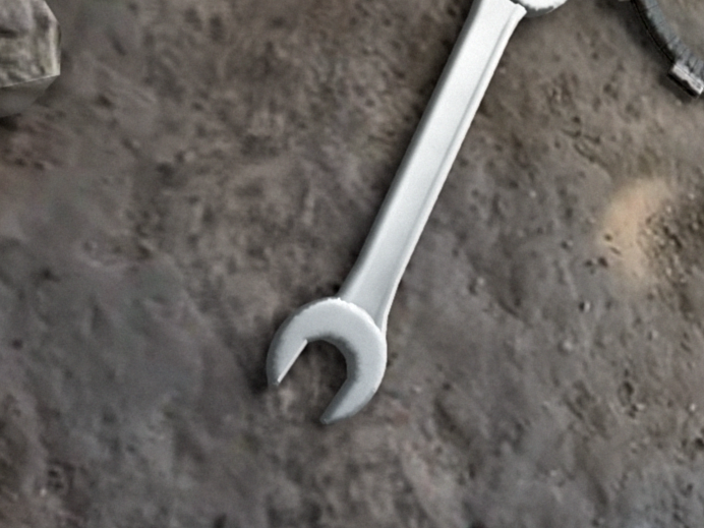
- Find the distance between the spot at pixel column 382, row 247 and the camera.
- 35.9 centimetres.
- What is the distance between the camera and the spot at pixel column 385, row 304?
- 35.6 centimetres.
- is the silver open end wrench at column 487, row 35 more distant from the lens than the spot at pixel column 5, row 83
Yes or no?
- Yes.
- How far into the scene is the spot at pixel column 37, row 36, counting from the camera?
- 29.6 centimetres.
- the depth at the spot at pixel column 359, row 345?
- 35.1 centimetres.
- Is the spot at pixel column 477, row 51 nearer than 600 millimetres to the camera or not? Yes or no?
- Yes.
